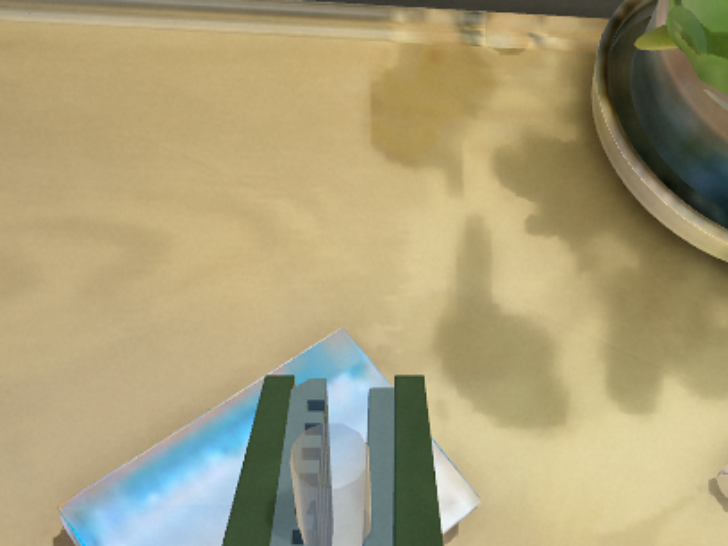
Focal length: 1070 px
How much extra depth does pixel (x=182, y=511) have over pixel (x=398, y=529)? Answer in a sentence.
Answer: My estimate is 8.2 inches.
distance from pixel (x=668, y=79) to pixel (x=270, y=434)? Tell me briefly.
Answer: Around 13.2 inches.
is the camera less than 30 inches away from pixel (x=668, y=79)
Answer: Yes.
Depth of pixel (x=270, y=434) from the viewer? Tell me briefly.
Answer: Roughly 4.7 inches from the viewpoint.
